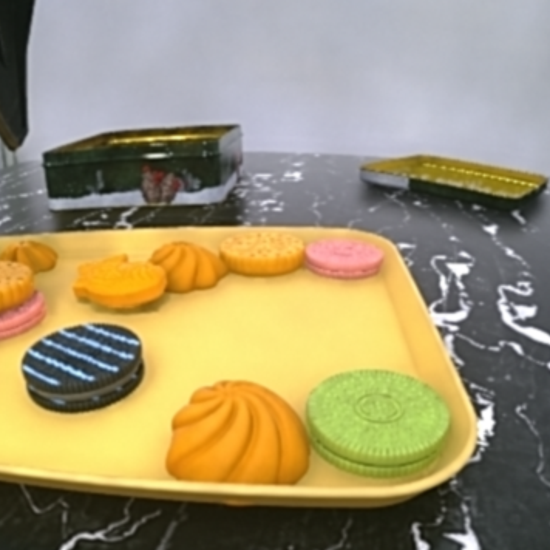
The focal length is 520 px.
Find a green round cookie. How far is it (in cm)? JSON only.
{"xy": [380, 441], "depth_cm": 14.2}
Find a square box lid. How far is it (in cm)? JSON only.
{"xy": [493, 189], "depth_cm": 50.8}
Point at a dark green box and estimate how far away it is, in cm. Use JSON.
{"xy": [71, 183], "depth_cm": 43.9}
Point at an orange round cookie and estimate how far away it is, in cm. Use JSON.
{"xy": [277, 261], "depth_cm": 27.2}
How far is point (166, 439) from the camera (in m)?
0.161
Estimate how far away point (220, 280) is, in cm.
27.5
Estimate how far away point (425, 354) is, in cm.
18.7
